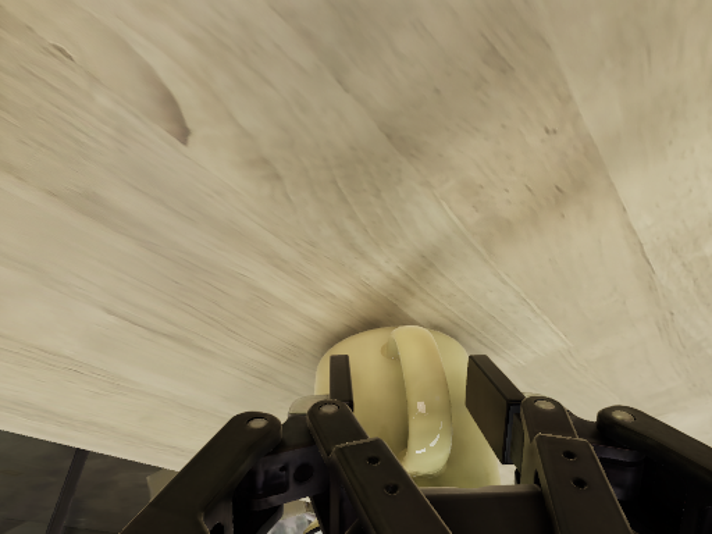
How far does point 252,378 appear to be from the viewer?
25.4 cm

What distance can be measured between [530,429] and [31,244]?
0.184 metres

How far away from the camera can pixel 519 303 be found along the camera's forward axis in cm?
21.3

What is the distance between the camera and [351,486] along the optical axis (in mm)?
83

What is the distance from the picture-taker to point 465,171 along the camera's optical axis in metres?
0.152

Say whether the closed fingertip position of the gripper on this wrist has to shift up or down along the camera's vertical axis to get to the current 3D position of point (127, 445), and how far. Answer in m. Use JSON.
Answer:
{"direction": "down", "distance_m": 0.089}

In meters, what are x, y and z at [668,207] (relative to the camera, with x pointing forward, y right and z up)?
(0.170, 0.122, 0.023)

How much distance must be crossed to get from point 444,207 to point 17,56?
137 mm

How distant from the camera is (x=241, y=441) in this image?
10.1 centimetres

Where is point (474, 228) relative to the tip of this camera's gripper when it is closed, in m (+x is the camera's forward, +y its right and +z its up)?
(0.006, 0.028, 0.057)

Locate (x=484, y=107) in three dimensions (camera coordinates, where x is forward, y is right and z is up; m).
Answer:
(0.134, 0.040, 0.049)

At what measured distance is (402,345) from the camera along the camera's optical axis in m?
0.167

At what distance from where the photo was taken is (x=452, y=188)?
0.516ft

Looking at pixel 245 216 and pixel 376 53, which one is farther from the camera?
pixel 245 216

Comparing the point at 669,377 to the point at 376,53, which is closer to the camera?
the point at 376,53

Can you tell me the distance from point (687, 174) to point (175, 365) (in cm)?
25.0

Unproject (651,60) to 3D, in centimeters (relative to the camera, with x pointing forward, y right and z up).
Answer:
(12.6, 8.6, 6.0)

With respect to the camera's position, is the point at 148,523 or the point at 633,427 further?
the point at 633,427

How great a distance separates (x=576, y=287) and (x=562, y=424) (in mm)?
113

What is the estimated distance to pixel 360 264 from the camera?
185 millimetres

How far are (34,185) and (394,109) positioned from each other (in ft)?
0.404

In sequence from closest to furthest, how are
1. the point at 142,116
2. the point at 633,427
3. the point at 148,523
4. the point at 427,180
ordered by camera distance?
the point at 148,523 < the point at 633,427 < the point at 142,116 < the point at 427,180

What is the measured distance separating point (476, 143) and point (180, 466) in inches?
13.74

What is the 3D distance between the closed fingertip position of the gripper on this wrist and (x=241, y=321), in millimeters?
89

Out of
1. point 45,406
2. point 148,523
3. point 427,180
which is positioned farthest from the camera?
point 45,406

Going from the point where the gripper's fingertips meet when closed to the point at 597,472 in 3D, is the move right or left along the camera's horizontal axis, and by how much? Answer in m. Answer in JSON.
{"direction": "right", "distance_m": 0.028}

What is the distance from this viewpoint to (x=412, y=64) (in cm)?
12.3
